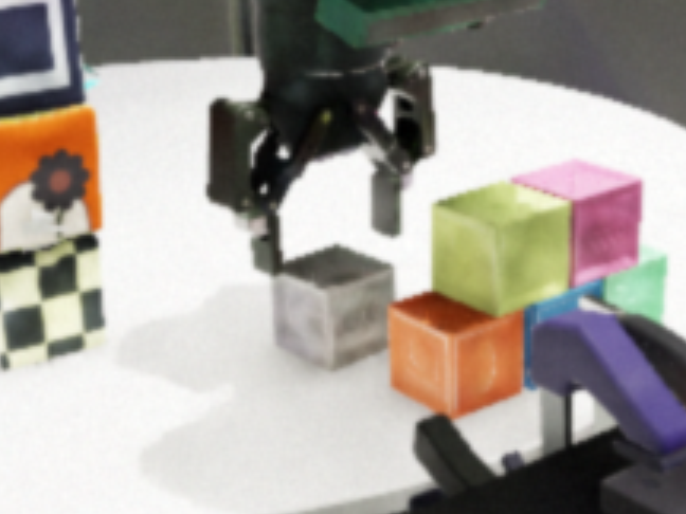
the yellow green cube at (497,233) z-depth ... 72 cm
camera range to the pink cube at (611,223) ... 78 cm
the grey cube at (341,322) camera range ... 80 cm
